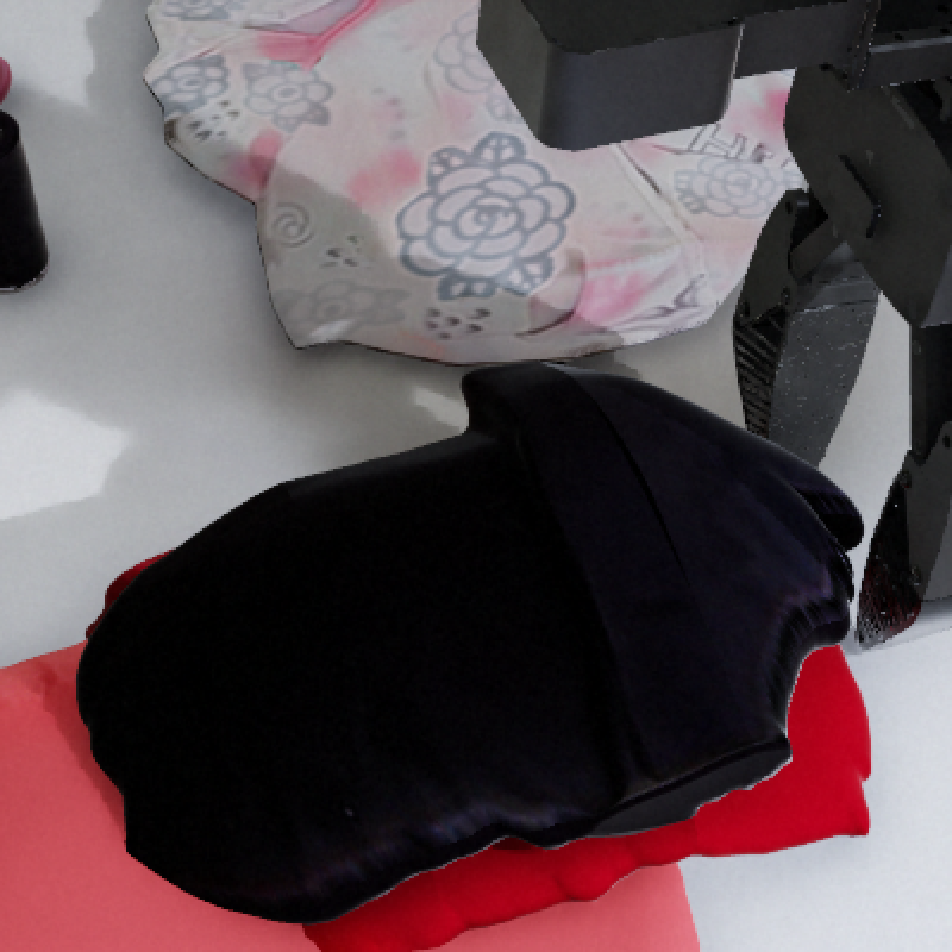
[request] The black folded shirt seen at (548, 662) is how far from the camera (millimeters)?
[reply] 815 mm.
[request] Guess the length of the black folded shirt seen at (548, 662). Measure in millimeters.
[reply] 205 mm.
